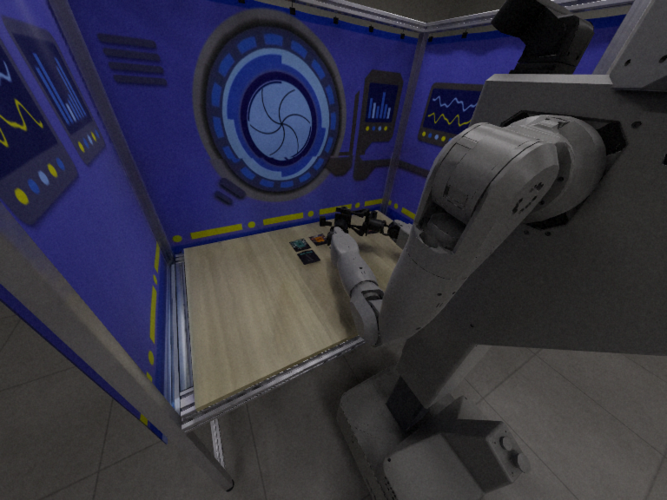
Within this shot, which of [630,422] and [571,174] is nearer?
[571,174]

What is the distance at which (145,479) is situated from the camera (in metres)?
0.960

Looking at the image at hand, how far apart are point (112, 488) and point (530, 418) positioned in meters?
2.008

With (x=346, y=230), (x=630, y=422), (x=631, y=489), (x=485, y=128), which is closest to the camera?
(x=485, y=128)

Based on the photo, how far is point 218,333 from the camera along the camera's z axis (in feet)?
2.323

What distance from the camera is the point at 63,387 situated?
1.209 meters

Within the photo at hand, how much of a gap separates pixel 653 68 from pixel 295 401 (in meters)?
1.518

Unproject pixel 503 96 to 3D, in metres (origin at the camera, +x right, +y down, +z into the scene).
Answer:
(0.276, -0.249, 0.371)

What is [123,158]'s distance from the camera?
75.2 centimetres

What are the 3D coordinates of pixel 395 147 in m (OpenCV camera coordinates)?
(0.353, -0.584, 1.294)

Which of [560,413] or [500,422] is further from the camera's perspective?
[560,413]

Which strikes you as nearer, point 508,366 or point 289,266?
point 289,266

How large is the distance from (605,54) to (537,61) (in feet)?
1.648

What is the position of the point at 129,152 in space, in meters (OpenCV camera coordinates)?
(-0.680, -0.326, 0.761)

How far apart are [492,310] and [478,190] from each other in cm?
32.4

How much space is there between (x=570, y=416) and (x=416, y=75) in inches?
78.88

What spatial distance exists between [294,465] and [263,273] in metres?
0.889

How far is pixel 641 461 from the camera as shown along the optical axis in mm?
1132

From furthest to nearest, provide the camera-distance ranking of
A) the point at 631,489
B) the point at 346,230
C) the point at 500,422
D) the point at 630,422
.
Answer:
the point at 630,422 > the point at 631,489 > the point at 346,230 > the point at 500,422

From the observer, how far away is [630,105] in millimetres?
267

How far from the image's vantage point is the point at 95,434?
106.5 centimetres

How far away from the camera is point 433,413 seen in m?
1.023

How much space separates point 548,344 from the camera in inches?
15.56
